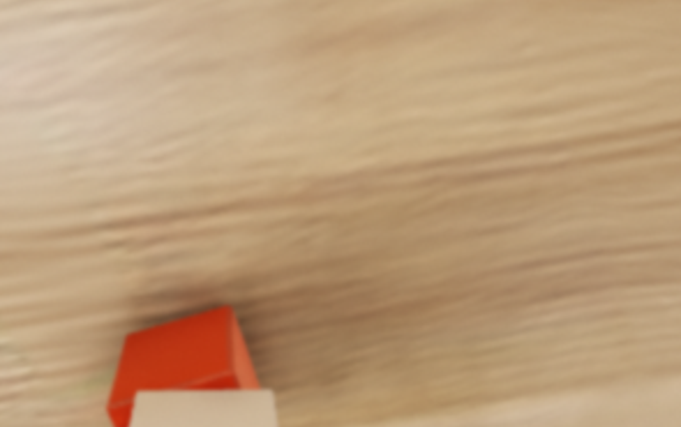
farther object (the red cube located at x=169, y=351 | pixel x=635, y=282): Pixel x=635, y=282.
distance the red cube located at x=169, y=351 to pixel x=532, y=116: 0.103 m.
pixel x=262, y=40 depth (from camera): 0.138 m.
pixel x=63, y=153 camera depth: 0.137 m.
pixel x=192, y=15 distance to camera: 0.133 m.
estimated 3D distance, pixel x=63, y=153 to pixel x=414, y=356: 0.106 m.
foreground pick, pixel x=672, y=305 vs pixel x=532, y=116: Pixel x=532, y=116.
